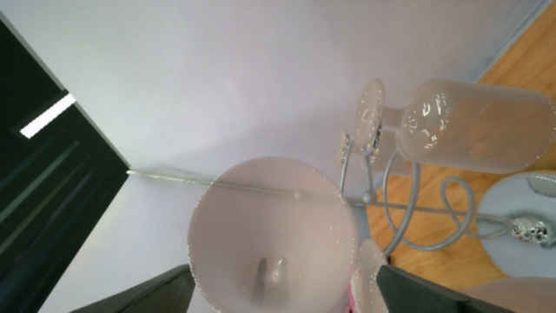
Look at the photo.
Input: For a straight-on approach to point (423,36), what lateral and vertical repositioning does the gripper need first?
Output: Right 25 centimetres / up 11 centimetres.
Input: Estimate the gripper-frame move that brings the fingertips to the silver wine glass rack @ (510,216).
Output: Right 30 centimetres / down 10 centimetres / forward 14 centimetres.
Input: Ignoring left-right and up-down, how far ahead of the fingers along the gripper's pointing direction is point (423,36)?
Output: ~35 centimetres.
